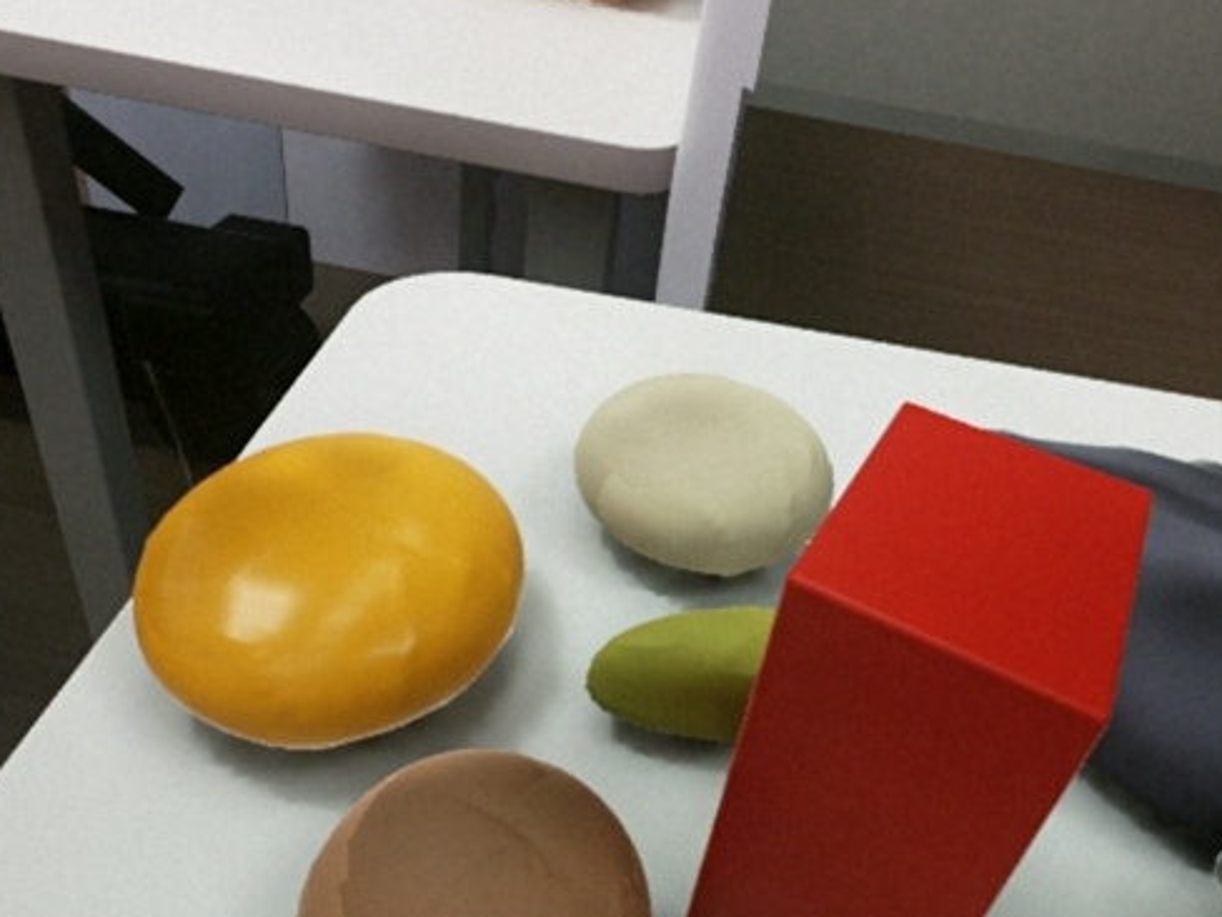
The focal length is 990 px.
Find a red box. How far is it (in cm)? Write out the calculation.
Location: (985, 557)
Opposite edges: (754, 689), (1070, 784)
Apparent span = √((1070 - 754)² + (784 - 689)²) = 330 px
True span ≈ 3.6 cm
Distance from the camera = focal length × true span / apparent span = 990 × 3.6 / 330 = 10.8 cm
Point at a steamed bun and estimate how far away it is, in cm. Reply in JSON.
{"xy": [729, 457], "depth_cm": 23.0}
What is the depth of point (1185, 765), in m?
0.189
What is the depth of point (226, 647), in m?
0.174
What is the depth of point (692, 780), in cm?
19.9
